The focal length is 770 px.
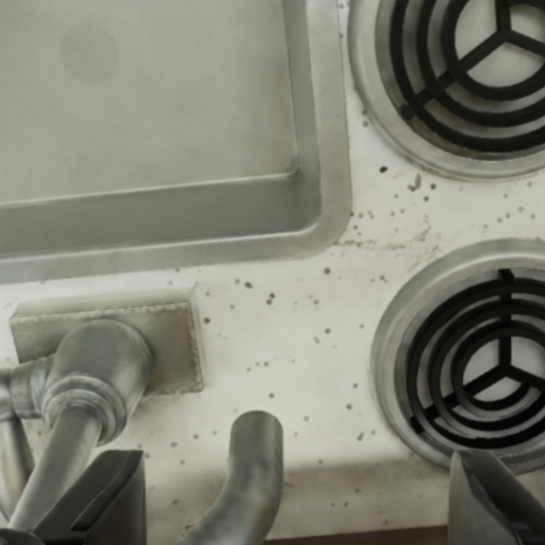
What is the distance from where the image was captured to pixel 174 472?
1.418 feet

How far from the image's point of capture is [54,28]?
407 millimetres

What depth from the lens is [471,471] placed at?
0.346 ft

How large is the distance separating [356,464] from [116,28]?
27.0 centimetres

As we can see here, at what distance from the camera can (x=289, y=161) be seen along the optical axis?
0.433 meters

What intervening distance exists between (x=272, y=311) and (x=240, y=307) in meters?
0.017

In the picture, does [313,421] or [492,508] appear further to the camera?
[313,421]

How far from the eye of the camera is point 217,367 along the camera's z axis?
0.407m

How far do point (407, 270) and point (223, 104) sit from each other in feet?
0.448

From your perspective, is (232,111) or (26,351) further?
(232,111)

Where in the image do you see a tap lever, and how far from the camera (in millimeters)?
[10, 478], 365 millimeters

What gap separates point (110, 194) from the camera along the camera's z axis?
0.440 m

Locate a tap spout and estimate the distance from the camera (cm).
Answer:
(212, 539), 22.6 cm

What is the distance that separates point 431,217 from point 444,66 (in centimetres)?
7.4

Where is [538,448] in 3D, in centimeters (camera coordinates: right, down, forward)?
(14.3, 9.5, 41.5)

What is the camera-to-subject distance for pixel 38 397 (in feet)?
1.157

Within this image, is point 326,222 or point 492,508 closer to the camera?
point 492,508

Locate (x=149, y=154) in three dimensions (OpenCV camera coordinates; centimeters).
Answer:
(-6.9, -6.6, 43.2)

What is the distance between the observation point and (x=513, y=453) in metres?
0.417
